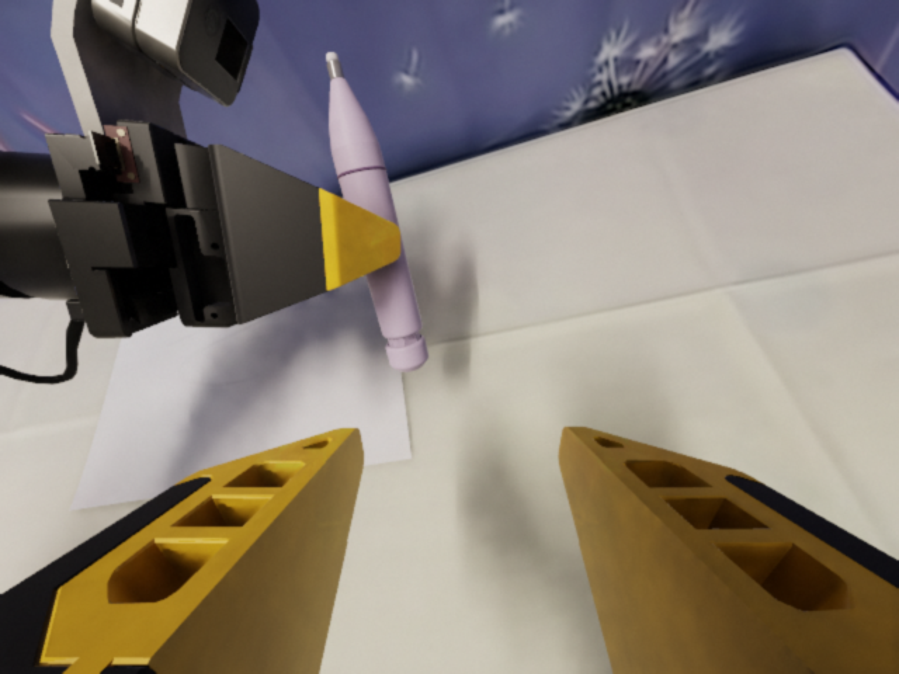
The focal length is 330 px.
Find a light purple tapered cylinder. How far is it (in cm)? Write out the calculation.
Pixel: (364, 145)
Edges: (331, 148), (376, 138)
Size in pixels = √((376 − 331)² + (148 − 138)²) = 46 px
Actual size ≈ 1.9 cm
Depth = focal length × actual size ÷ size in pixels = 330 × 1.9 ÷ 46 = 13.6 cm
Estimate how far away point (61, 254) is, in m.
0.115
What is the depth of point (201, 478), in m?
0.064
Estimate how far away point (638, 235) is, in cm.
24.8
